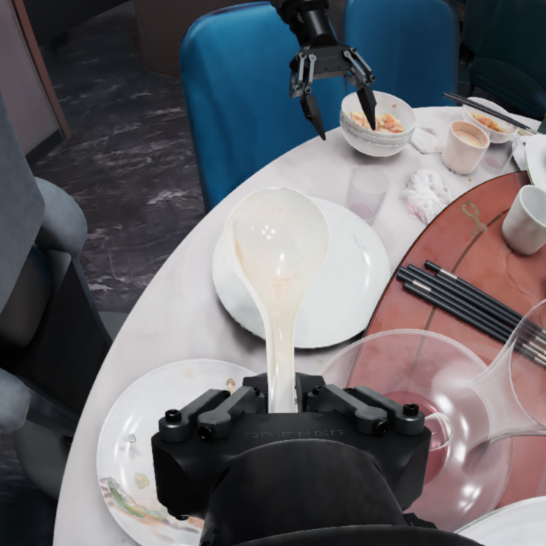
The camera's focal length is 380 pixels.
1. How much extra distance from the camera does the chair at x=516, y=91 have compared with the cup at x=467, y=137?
From the viewpoint, the chair at x=516, y=91 is farther than the cup at x=467, y=137 by approximately 0.873 meters.
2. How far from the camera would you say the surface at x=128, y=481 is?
The estimated depth of the surface at x=128, y=481 from the camera is 0.319 meters.
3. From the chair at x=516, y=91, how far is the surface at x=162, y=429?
distance from the chair at x=516, y=91 to the surface at x=162, y=429 is roughly 2.025 meters
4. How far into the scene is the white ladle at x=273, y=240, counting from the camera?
The white ladle at x=273, y=240 lies at roughly 0.287 meters from the camera.
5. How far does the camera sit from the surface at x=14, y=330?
Looking through the camera, the surface at x=14, y=330 is about 0.303 meters away.
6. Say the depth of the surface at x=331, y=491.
The surface at x=331, y=491 lies at roughly 0.063 meters from the camera.
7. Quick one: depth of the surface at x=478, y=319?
From the lens, the surface at x=478, y=319 is about 0.379 meters away.
